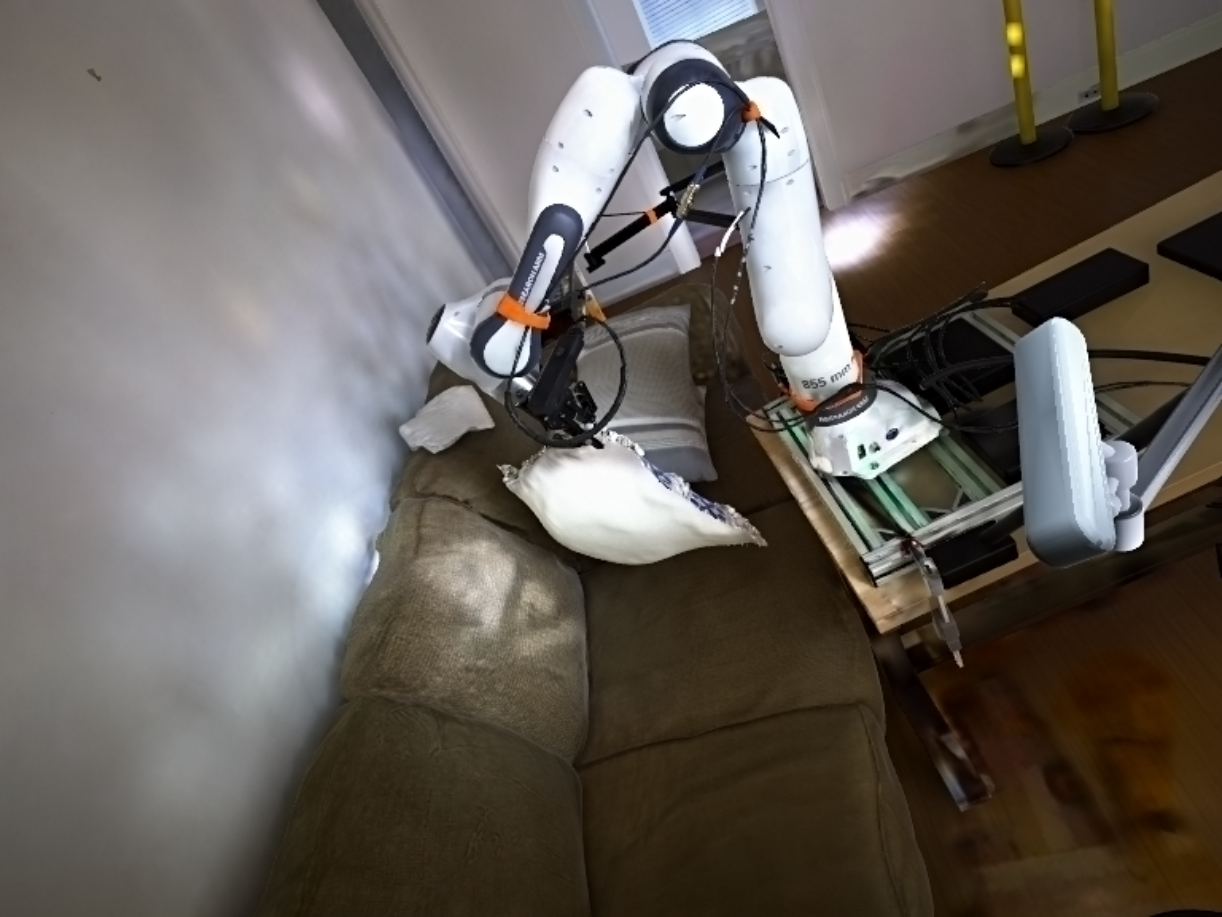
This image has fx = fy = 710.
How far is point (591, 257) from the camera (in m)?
1.531
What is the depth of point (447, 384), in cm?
202.9
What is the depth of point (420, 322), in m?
2.456
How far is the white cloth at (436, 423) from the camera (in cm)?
189.1
